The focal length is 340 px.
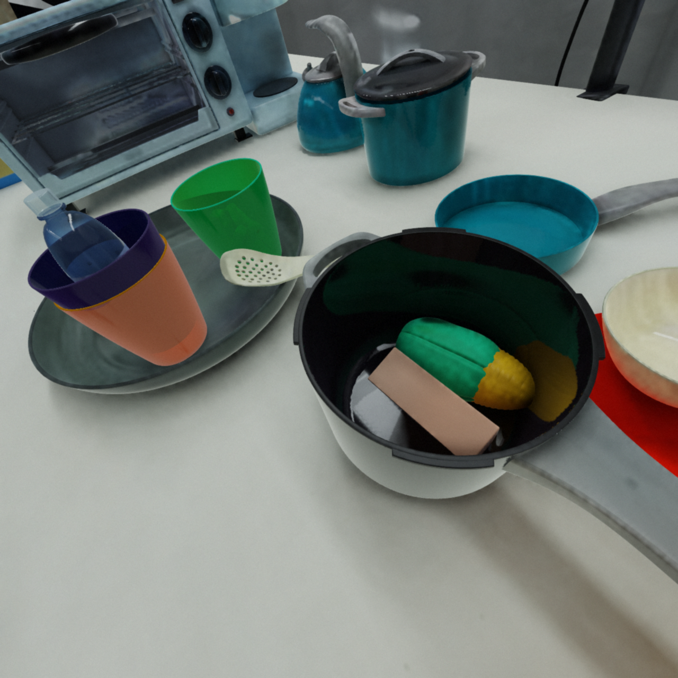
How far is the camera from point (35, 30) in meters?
0.377

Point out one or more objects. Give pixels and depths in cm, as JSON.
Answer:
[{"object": "pinkish-tan rectangular block", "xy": [442, 406], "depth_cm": 12.1}, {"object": "green plastic cup", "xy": [231, 198], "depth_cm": 24.5}, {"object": "orange cup", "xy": [153, 331], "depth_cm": 22.8}]

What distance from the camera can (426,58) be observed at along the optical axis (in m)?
0.316

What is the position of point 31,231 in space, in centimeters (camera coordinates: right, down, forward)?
(-47.6, -16.6, 52.8)

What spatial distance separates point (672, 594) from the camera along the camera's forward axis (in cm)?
13.5

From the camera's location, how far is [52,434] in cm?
26.0

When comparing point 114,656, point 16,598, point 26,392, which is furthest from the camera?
point 26,392

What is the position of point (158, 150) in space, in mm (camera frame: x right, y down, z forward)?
(-262, -274, 496)

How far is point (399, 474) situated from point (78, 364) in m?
0.287

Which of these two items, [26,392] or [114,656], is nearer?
[114,656]

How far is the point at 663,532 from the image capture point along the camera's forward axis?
0.309 feet

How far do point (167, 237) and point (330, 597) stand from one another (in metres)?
0.383

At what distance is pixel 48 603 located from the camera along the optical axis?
185 millimetres

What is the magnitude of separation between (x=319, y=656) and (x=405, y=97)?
1.280ft

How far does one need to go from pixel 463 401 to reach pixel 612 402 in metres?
0.121

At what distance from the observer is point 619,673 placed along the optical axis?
0.412 ft

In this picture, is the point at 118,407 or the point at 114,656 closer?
the point at 114,656

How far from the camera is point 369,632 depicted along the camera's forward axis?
0.487 feet
